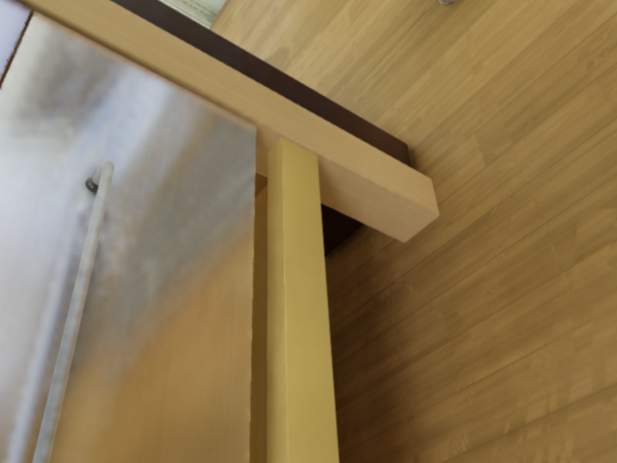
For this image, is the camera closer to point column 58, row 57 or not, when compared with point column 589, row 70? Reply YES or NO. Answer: YES
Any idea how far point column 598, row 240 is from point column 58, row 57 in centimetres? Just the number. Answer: 48
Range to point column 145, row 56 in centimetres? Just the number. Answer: 58
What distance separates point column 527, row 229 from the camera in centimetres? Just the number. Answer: 63
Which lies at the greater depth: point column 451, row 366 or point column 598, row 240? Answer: point column 451, row 366
